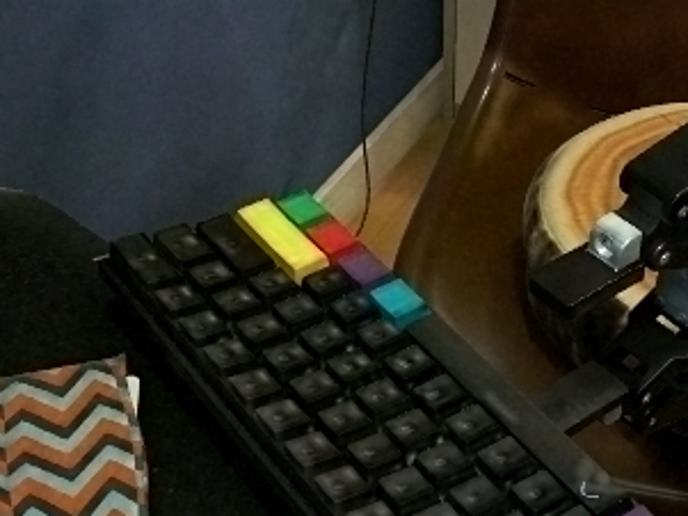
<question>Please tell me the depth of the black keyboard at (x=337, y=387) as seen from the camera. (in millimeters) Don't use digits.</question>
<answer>four hundred eighty-eight millimetres</answer>
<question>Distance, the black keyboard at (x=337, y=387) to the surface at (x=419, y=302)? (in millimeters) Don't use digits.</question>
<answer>sixty-two millimetres</answer>
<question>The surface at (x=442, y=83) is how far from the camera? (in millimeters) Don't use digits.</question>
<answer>one thousand nine hundred seventy-four millimetres</answer>
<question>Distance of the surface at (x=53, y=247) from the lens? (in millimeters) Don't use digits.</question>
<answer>six hundred twelve millimetres</answer>
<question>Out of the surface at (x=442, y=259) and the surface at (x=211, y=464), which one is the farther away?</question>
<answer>the surface at (x=442, y=259)</answer>
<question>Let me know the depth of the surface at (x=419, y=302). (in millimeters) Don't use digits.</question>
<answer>five hundred thirty-three millimetres</answer>
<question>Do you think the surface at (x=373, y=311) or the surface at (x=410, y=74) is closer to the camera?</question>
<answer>the surface at (x=373, y=311)</answer>
